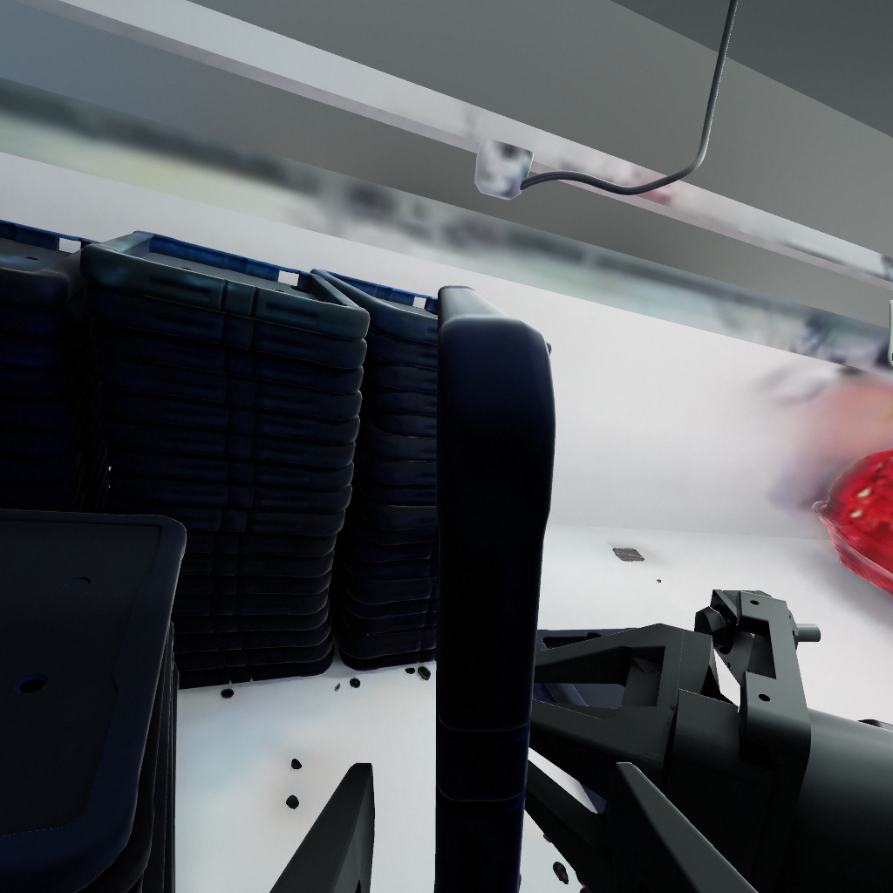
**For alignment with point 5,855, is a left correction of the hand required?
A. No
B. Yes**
B

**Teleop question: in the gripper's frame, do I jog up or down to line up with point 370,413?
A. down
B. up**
A

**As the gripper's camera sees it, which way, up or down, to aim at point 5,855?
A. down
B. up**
A

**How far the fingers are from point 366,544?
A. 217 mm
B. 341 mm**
B

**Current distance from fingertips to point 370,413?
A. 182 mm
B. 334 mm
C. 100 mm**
B

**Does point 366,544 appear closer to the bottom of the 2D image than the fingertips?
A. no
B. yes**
A

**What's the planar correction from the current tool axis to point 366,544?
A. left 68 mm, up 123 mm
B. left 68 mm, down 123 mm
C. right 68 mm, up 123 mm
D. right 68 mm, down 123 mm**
B

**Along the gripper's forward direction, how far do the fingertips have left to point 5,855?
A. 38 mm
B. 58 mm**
A

